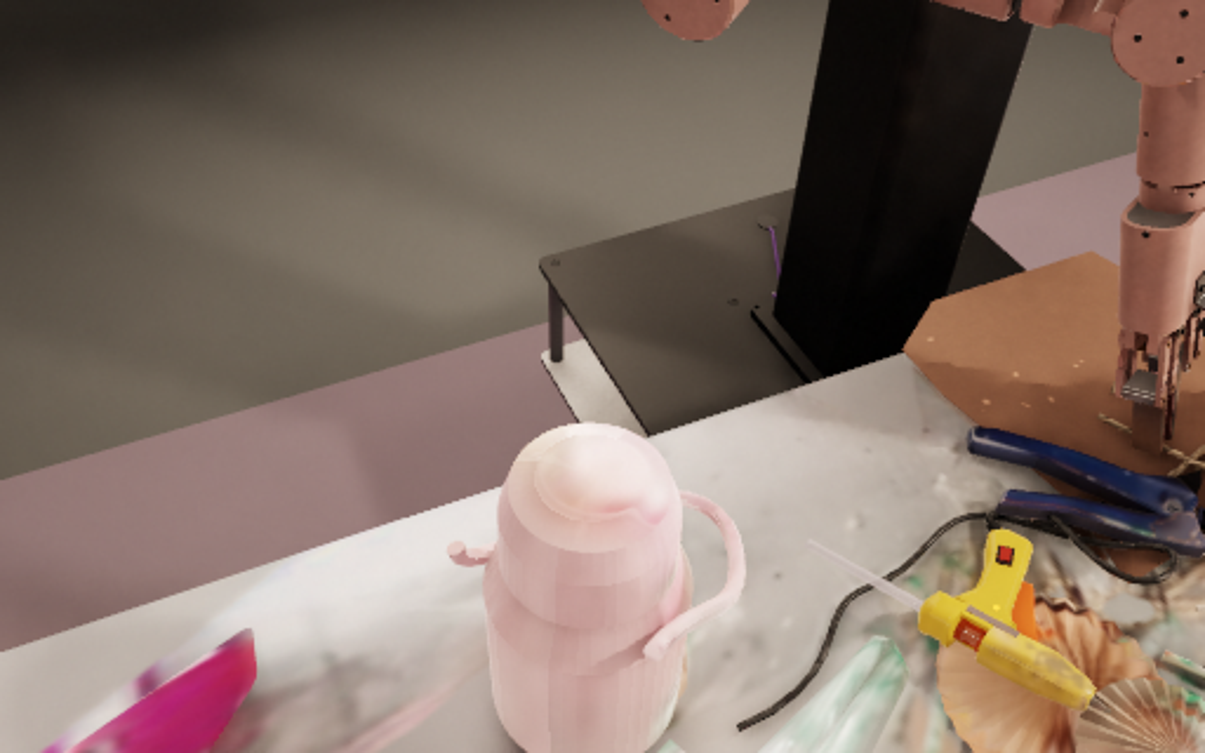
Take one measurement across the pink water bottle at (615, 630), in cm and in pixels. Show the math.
Actual size ≈ 13.6 cm
Edges: (489, 660), (733, 604)
Size in the image = √((733 − 489)² + (660 − 604)²) = 250 px
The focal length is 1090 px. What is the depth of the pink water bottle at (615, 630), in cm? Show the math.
Depth = focal length × actual size / size in the image = 1090 × 13.6 / 250 = 59.3 cm
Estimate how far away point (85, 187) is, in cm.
201.8
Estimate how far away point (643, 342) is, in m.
1.287
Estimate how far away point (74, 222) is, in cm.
194.4
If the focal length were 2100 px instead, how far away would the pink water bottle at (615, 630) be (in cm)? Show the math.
Depth = focal length × actual size / size in the image = 2100 × 13.6 / 250 = 114.2 cm
